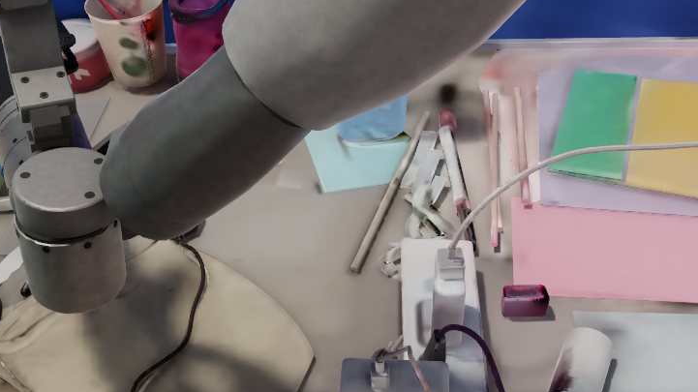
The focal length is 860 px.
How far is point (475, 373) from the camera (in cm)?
55.0
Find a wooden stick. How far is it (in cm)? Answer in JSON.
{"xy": [402, 165], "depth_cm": 73.1}
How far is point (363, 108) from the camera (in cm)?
37.7
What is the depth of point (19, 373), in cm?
60.6
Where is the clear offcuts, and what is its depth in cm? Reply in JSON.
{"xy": [422, 176], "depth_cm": 71.4}
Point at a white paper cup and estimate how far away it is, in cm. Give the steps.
Position in the image: (132, 43)
Endpoints: (101, 46), (163, 20)
Span in pixels = √((163 - 101)² + (46 - 20)²) = 67 px
Physical span ≈ 6.5 cm
Depth = focal length × physical span / span in pixels = 860 × 6.5 / 67 = 83.4 cm
